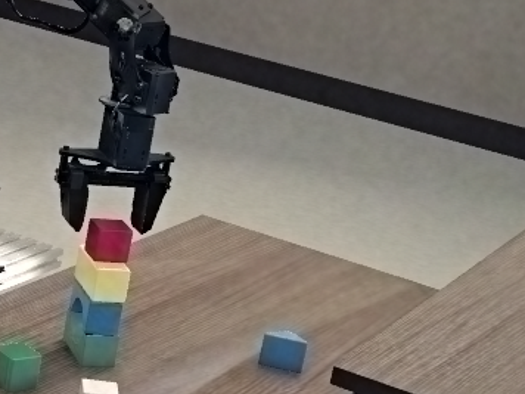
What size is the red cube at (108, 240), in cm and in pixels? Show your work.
Actual size ~ 4.0 cm
Endpoints: (85, 238), (131, 243)
Apparent size = sqrt((131 - 85)**2 + (243 - 238)**2) = 46 px
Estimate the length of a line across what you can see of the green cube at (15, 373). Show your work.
Actual size ~ 4.2 cm
Endpoints: (15, 342), (15, 391)
Apparent size = 391 - 342 = 49 px
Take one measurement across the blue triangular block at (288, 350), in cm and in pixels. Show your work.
Actual size ~ 3.8 cm
Endpoints: (262, 345), (305, 354)
Apparent size = sqrt((305 - 262)**2 + (354 - 345)**2) = 44 px
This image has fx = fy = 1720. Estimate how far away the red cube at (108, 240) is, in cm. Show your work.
Depth = focal length * actual size / apparent size = 1720 * 4.0 / 46 = 149.6 cm
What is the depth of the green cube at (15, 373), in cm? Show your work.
Depth = focal length * actual size / apparent size = 1720 * 4.2 / 49 = 147.4 cm
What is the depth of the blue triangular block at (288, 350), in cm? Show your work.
Depth = focal length * actual size / apparent size = 1720 * 3.8 / 44 = 148.5 cm
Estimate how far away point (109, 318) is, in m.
1.444
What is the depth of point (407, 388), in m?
1.153
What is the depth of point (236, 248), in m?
1.827
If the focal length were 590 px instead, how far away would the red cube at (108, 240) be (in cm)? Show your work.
Depth = focal length * actual size / apparent size = 590 * 4.0 / 46 = 51.3 cm
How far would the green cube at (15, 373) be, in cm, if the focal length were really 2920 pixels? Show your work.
Depth = focal length * actual size / apparent size = 2920 * 4.2 / 49 = 250.3 cm
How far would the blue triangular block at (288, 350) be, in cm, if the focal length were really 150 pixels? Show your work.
Depth = focal length * actual size / apparent size = 150 * 3.8 / 44 = 13.0 cm
